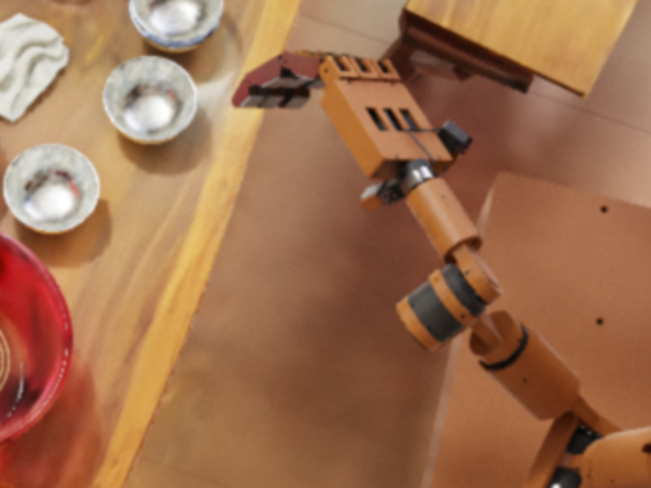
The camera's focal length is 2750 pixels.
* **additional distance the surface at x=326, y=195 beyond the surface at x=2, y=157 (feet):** 3
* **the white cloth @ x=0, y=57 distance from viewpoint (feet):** 12
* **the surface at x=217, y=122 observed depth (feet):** 12
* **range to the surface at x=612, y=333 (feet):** 13
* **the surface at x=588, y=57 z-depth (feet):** 13
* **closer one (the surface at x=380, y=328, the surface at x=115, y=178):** surface at x=115, y=178
